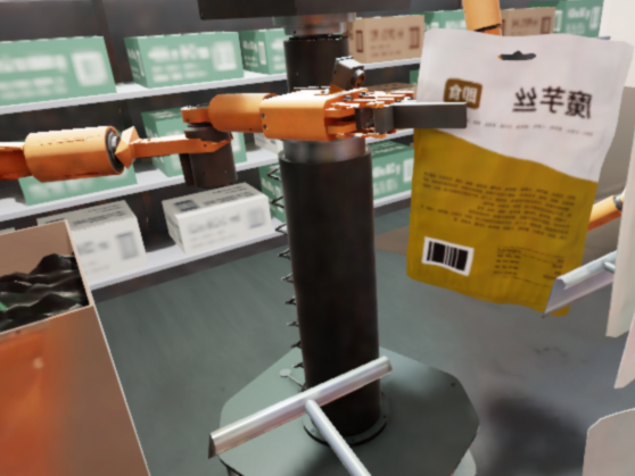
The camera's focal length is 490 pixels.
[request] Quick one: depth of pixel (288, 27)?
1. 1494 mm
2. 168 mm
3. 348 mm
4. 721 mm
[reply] 4
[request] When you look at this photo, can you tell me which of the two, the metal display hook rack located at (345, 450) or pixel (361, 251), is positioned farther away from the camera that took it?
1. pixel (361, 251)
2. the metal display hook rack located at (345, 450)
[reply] 1
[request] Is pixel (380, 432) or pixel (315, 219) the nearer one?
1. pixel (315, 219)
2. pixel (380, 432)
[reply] 1
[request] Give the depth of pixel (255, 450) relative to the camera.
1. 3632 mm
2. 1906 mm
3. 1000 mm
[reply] 3
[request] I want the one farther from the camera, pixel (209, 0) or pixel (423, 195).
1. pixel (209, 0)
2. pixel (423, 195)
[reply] 1
